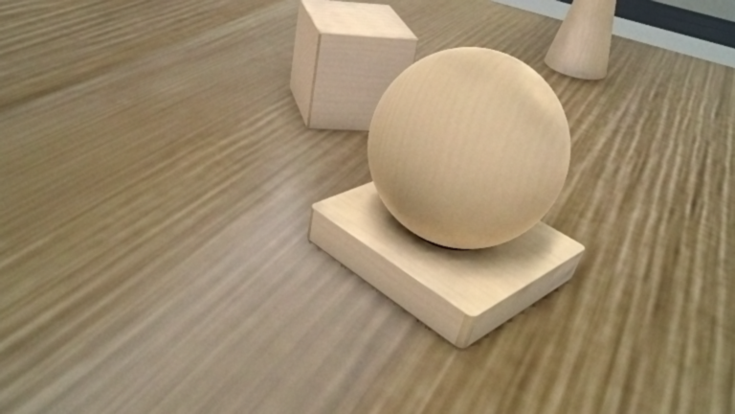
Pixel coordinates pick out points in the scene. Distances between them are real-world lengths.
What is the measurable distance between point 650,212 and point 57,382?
0.514 feet

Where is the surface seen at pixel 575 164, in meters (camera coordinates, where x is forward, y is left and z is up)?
(0.231, -0.062, 0.013)

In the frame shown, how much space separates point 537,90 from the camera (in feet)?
0.484

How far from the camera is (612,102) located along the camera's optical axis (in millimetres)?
282

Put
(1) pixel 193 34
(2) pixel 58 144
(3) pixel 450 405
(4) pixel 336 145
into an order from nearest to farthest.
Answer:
(3) pixel 450 405 < (2) pixel 58 144 < (4) pixel 336 145 < (1) pixel 193 34

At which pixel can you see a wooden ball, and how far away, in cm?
(448, 161), 14.2 cm

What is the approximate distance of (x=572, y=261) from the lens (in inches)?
6.70

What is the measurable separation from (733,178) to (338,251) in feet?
0.466

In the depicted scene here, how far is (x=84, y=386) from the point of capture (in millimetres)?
127

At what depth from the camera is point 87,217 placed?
0.553 ft

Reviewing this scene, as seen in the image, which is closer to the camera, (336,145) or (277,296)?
(277,296)

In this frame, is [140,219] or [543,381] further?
[140,219]

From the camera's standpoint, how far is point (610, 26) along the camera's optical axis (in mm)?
294

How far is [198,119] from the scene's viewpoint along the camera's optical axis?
8.57 inches

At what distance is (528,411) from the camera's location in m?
0.138

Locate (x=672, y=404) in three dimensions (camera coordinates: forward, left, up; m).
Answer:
(0.146, -0.058, -0.037)

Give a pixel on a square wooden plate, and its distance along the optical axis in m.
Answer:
(366, 235), 0.163 m

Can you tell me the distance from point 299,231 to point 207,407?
0.058 m

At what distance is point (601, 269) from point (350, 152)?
0.074 metres
